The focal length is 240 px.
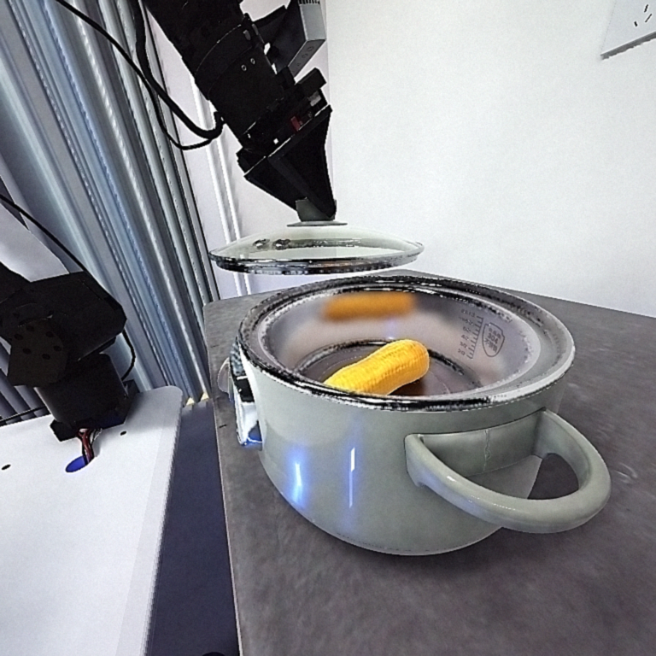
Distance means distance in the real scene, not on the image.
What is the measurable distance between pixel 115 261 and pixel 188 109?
707 mm

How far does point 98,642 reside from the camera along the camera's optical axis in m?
0.13

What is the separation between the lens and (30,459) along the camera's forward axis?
23.4 cm

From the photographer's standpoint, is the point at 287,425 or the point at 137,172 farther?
the point at 137,172

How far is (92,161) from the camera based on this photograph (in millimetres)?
903

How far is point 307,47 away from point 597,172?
624 millimetres

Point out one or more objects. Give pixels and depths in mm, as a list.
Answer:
- pale green pot (467, 458): 104 mm
- clear glass lid (260, 253): 191 mm

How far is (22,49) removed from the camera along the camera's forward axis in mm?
769

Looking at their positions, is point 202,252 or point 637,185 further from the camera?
point 202,252

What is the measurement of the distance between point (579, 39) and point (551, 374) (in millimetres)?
774

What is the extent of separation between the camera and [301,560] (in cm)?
15.9

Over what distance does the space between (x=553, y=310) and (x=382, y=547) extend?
0.61 meters

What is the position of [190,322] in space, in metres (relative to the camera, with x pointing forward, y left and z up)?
(1.232, 0.710, 0.029)

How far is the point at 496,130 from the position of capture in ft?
1.99

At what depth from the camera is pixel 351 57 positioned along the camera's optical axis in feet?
3.23

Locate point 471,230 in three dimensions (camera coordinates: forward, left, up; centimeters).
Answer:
(72.0, -43.5, 29.6)

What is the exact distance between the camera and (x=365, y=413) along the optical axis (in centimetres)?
10.2
